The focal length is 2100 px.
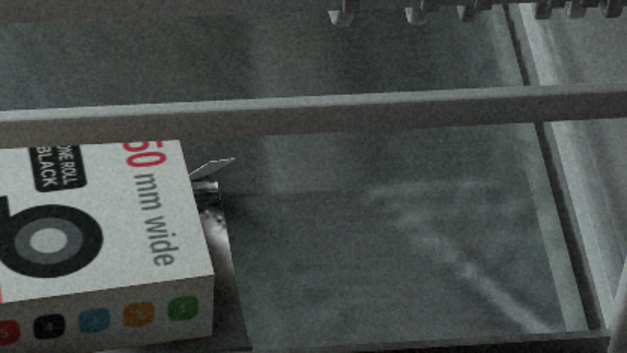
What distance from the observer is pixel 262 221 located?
5.016ft

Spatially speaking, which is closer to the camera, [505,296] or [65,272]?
[65,272]

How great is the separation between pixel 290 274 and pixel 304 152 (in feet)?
0.393

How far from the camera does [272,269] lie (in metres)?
1.499

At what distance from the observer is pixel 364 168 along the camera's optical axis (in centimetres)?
157.1

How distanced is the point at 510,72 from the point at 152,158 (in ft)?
1.108

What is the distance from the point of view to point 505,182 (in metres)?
1.571

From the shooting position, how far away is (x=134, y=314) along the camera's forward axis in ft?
4.489

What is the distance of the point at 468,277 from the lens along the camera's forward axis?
150.6cm

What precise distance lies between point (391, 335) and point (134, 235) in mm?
202

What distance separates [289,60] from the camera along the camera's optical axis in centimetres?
164.3

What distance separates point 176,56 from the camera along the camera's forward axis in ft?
5.376

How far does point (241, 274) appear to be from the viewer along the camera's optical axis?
4.902 feet

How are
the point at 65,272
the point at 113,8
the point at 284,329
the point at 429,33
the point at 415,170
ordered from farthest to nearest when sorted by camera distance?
the point at 429,33 > the point at 415,170 > the point at 284,329 > the point at 65,272 > the point at 113,8

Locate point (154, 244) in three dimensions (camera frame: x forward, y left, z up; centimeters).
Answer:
(138.4, 10.5, -4.5)

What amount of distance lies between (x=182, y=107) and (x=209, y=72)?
0.444 metres

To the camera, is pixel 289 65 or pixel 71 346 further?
pixel 289 65

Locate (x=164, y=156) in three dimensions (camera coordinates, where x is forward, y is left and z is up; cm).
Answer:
(145.5, 10.3, 1.4)

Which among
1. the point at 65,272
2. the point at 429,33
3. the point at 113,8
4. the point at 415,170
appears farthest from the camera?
the point at 429,33

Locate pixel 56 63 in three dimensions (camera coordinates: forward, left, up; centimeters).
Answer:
(162.5, 19.9, 8.7)

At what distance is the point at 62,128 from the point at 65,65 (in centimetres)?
45.0

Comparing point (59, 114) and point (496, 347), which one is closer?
point (59, 114)

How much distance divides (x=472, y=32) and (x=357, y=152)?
0.167m
